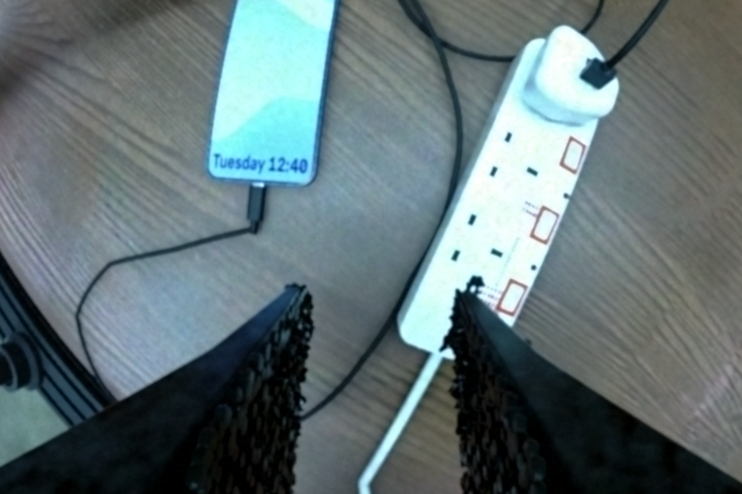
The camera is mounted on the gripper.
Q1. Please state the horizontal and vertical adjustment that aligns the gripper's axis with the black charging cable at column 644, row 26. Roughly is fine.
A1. right: 12 cm, up: 7 cm

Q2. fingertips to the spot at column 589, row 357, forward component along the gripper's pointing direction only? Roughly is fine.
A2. 10 cm

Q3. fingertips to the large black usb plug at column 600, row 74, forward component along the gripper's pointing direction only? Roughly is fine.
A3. 11 cm

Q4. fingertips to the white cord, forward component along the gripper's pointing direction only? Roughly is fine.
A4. 9 cm

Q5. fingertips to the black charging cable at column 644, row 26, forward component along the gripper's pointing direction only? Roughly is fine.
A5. 10 cm

